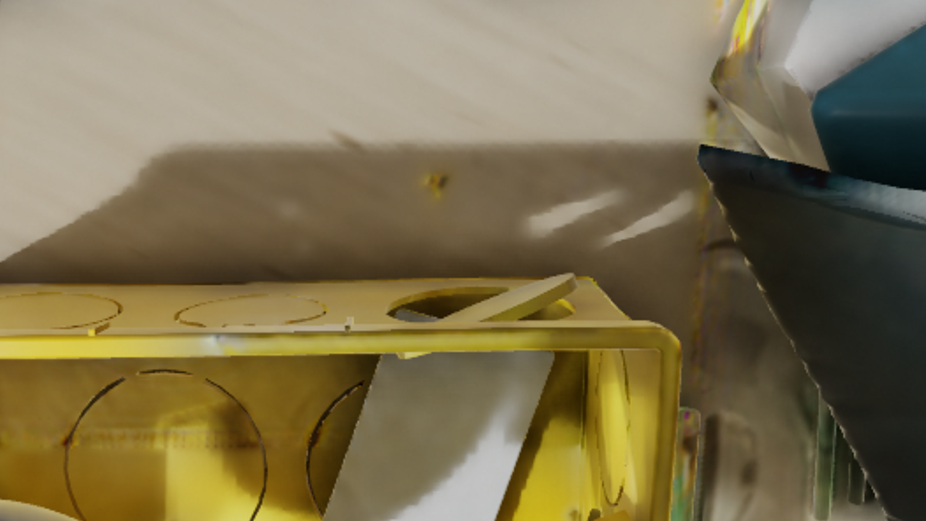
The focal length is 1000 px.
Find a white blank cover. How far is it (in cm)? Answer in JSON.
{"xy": [409, 481], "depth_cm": 15.0}
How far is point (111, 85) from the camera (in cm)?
15.0
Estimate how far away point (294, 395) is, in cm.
15.5
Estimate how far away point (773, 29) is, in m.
0.132
